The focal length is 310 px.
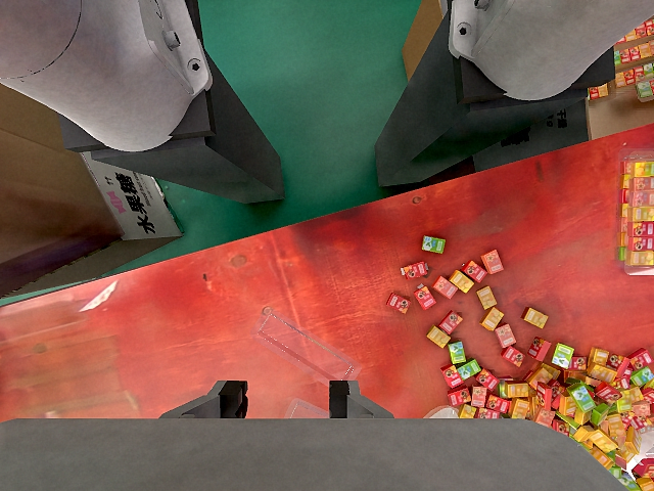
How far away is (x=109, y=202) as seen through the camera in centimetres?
76.7

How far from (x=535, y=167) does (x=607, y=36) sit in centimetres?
13.7

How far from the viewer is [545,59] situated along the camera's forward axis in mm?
295

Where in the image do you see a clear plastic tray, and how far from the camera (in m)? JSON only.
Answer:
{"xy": [285, 346], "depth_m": 0.381}

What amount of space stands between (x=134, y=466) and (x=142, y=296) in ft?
1.124

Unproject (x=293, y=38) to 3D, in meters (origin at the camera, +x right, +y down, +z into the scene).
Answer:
(-0.110, -0.687, 1.021)

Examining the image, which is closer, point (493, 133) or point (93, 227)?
point (493, 133)

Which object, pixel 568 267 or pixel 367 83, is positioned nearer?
pixel 568 267

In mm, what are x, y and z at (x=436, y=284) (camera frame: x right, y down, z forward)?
(132, 47, 369)

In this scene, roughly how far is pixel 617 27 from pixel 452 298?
285mm

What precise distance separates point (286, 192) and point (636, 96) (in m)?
0.871

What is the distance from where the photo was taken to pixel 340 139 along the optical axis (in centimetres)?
103.8

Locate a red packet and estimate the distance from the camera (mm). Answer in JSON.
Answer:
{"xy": [544, 399], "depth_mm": 352}

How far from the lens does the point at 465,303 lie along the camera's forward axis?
1.238 ft

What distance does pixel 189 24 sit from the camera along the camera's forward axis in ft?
1.121

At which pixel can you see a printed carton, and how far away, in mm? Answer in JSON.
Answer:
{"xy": [143, 223], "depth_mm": 863}

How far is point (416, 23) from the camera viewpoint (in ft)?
2.816

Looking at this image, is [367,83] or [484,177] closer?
[484,177]

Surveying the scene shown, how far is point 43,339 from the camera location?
0.384 metres

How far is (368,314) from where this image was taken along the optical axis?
0.379m

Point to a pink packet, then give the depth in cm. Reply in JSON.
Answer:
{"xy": [441, 285], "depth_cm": 36.9}
